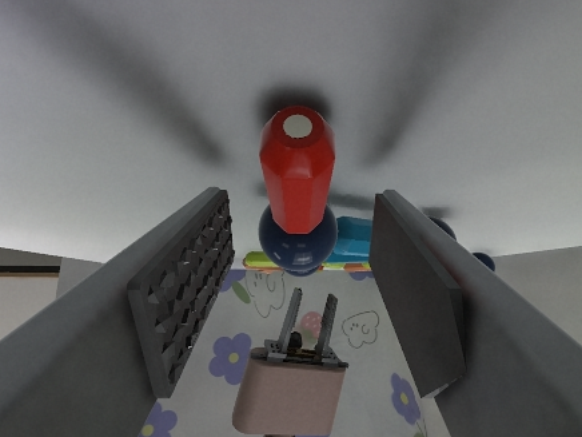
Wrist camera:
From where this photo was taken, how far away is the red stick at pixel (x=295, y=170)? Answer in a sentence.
The red stick at pixel (x=295, y=170) has a depth from the camera of 6.0 cm.
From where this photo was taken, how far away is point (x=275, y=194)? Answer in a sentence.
Point (x=275, y=194) has a depth from the camera of 7.5 cm.
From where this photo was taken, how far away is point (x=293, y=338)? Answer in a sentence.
Point (x=293, y=338) has a depth from the camera of 44.5 cm.
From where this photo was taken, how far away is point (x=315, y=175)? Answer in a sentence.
Point (x=315, y=175) has a depth from the camera of 6.2 cm.
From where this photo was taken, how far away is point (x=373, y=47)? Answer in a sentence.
Point (x=373, y=47) has a depth from the camera of 4.9 cm.
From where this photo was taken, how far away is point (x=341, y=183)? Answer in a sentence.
Point (x=341, y=183) has a depth from the camera of 11.4 cm.
